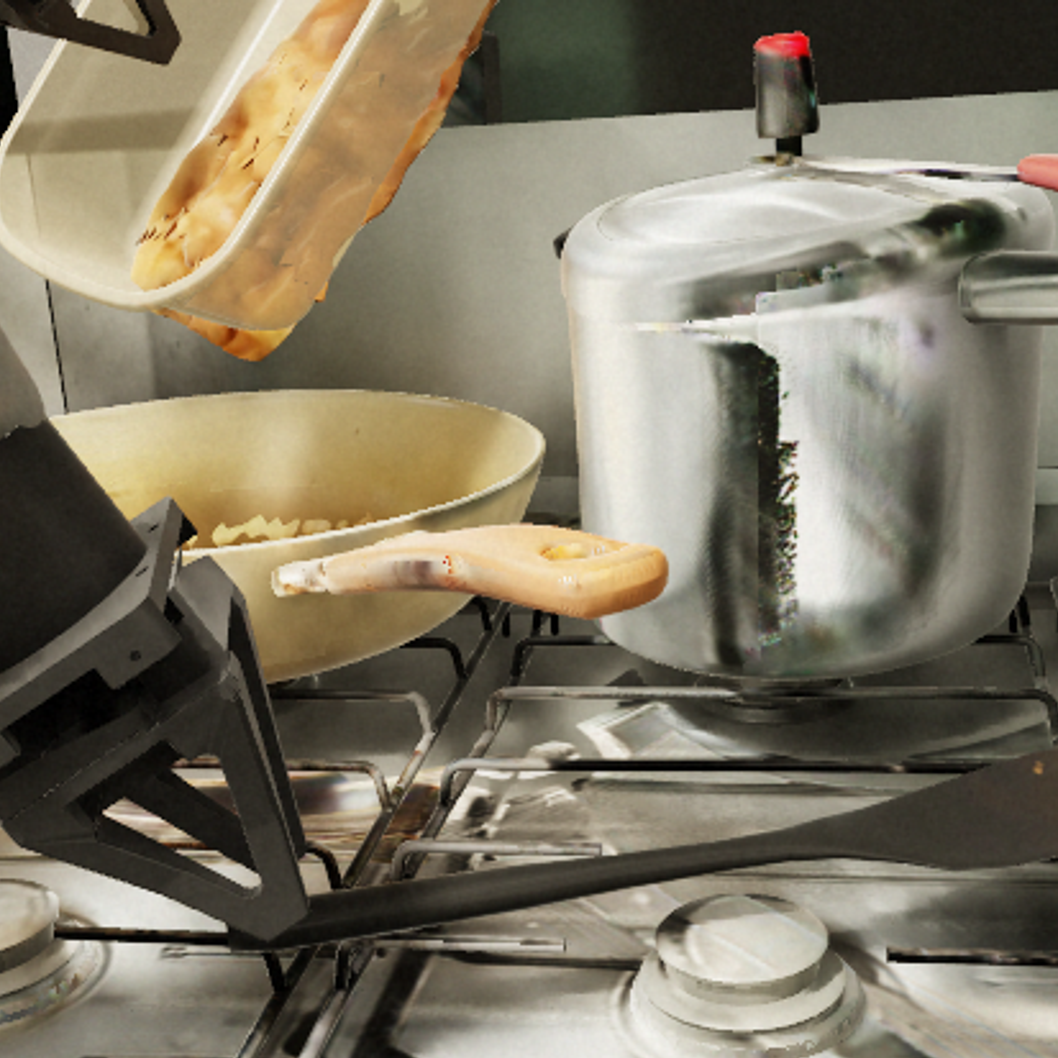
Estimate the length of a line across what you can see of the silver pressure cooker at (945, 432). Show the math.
Actual span ≈ 17.3 cm
Opposite edges: (942, 655), (950, 202)
Span in the image = √((950 - 942)² + (655 - 202)²) = 453 px
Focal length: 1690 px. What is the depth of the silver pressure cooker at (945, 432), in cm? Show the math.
Distance from the camera = focal length · actual span / span in the image = 1690 · 17.3 / 453 = 64.5 cm
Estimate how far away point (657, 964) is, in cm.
51.6
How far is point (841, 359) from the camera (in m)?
0.60
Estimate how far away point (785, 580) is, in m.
0.63
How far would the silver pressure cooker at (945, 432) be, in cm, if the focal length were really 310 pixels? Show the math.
Distance from the camera = focal length · actual span / span in the image = 310 · 17.3 / 453 = 11.8 cm
